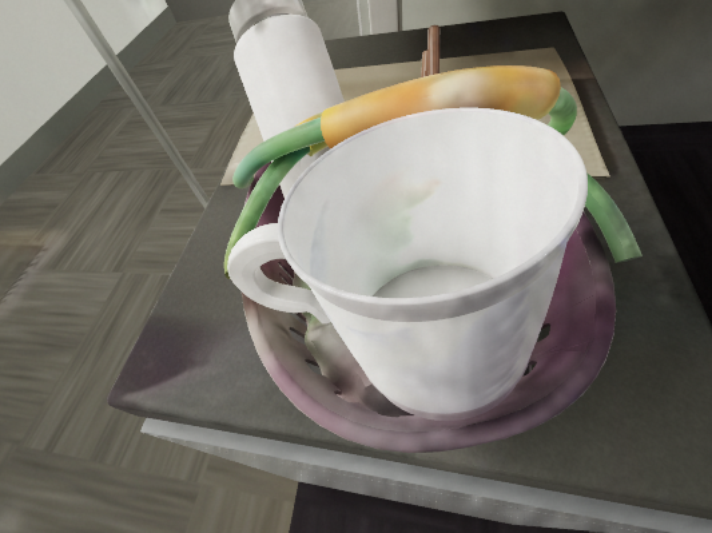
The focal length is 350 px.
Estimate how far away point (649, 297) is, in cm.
22.3
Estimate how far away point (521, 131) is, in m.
0.093
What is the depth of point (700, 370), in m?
0.195
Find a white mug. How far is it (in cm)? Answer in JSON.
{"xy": [429, 190], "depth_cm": 12.8}
